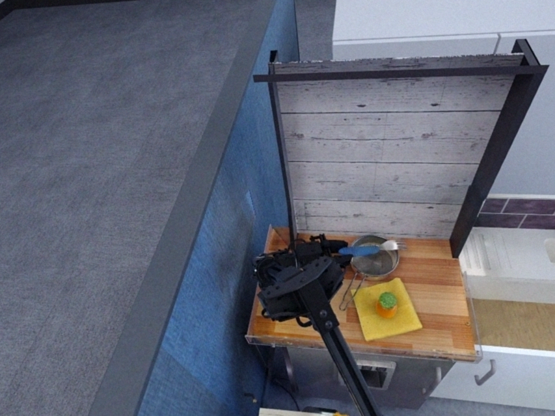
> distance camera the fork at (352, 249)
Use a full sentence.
The distance from the camera to the fork at (352, 249) comes out to 73.3 cm.
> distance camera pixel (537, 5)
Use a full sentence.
The distance from the camera to pixel (537, 5) comes out to 105.2 cm.
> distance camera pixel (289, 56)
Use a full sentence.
The distance from the camera to pixel (289, 56) comes out to 140.6 cm.
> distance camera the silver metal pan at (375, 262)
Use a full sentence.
The distance from the camera to the silver metal pan at (375, 262) comes out to 77.3 cm.
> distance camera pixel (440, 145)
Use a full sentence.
The distance from the camera to pixel (440, 145) comes out to 59.4 cm.
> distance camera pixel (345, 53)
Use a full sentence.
The distance from the camera to pixel (345, 53) comes out to 108.1 cm.
